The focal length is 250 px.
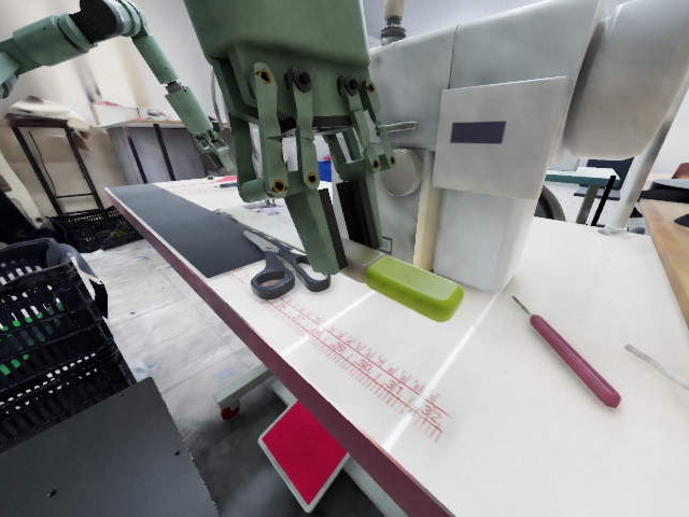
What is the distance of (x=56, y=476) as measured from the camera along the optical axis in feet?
1.745

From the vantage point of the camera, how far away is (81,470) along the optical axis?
53.7 cm

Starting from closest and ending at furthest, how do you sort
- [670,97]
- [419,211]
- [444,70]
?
[670,97] → [444,70] → [419,211]

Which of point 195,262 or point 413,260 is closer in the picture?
point 413,260

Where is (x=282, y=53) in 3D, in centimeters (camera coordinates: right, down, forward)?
(-2.7, -9.5, 12.2)

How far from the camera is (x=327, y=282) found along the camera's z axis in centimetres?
26.2

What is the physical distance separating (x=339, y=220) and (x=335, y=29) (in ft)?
0.701

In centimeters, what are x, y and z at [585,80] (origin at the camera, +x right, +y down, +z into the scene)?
(14.7, -10.8, 13.8)

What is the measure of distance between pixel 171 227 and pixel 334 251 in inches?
16.43

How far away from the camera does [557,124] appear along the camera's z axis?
140mm

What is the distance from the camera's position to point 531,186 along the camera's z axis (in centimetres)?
15.8

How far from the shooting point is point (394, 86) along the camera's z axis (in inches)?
8.81

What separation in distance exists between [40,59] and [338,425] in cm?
92.2

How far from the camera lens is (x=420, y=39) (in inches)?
7.74

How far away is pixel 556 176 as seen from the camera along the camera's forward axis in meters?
1.121

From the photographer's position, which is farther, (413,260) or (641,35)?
(413,260)

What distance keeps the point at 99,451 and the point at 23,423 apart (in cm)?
51.8

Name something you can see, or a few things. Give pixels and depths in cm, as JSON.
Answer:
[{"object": "small rounded green block", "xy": [405, 283], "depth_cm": 13.9}, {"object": "black handled scissors", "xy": [278, 289], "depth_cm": 25.2}, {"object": "black plastic basket", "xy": [82, 315], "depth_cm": 87.0}, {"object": "long dark fabric strip", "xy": [230, 251], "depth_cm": 36.0}]
